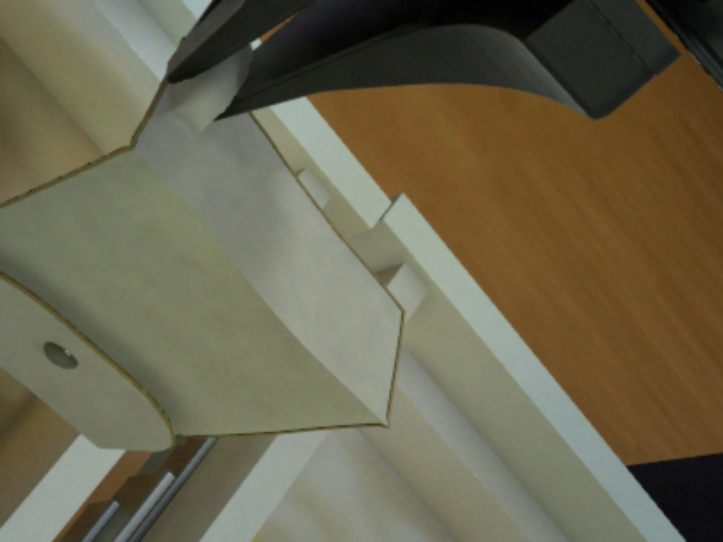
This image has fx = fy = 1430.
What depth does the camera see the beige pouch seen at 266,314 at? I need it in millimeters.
320 millimeters
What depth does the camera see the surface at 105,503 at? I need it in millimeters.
583 millimeters
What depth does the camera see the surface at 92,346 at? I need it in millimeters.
366 millimeters
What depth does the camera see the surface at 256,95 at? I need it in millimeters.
302 millimeters
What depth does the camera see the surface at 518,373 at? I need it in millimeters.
649 millimeters
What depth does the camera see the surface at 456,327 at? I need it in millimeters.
643 millimeters
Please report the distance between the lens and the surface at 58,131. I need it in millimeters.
632 millimeters
